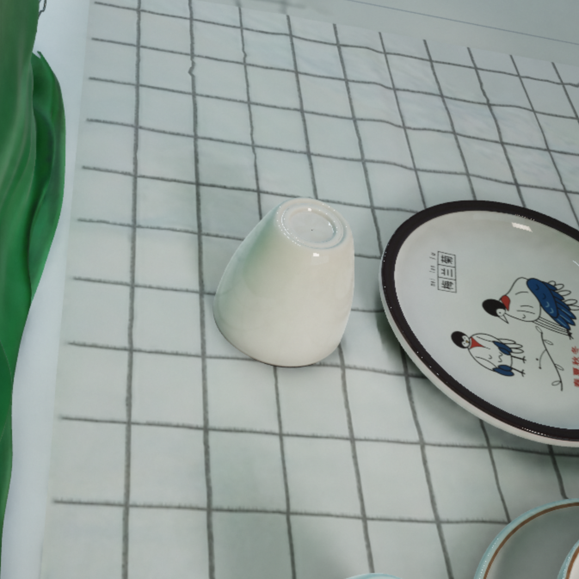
### Could you figure out which of the cup at (303, 299) and the white plate at (554, 295) is farther away?
the white plate

### what is distance between the surface at (558, 569) and the cup at (303, 299)
about 7.3 inches

### What distance separates the surface at (292, 30) from the camera?
about 31.5 inches

### Depth ordering question: the surface at (356, 501) in front of the surface at (358, 330) relative to the camera? Yes or no?
yes

### What is the Euclidean distance between the white plate at (554, 295) and the surface at (557, 450)?
about 4.6 inches

### More than 40 inches between the camera and the surface at (558, 569)? Yes or no?
no

